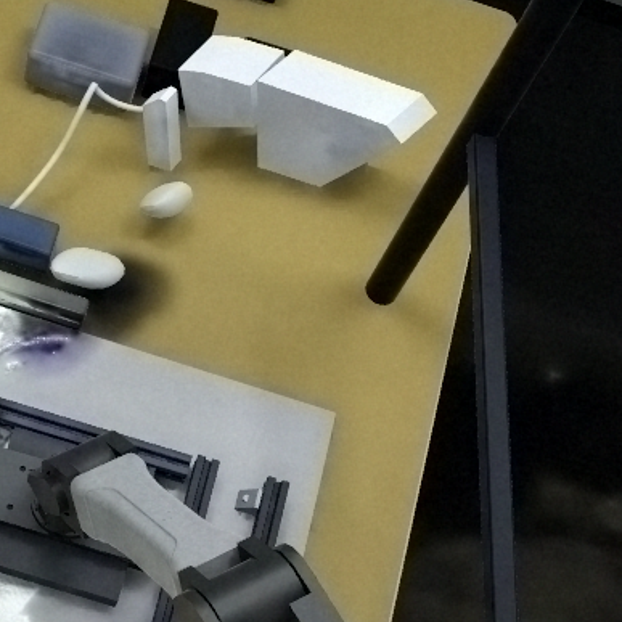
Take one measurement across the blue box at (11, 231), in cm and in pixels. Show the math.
Physical size ≈ 5.5 cm
Edges: (2, 261), (19, 210)
Size in pixels = √((19 - 2)² + (261 - 210)²) = 54 px
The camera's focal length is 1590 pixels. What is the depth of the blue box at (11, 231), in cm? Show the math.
Depth = focal length · physical size / size in pixels = 1590 · 5.5 / 54 = 161.9 cm
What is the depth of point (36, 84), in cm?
170.3
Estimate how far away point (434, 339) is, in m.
1.665
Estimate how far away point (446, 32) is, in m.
1.841
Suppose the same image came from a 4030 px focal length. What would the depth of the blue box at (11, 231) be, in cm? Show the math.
Depth = focal length · physical size / size in pixels = 4030 · 5.5 / 54 = 410.5 cm
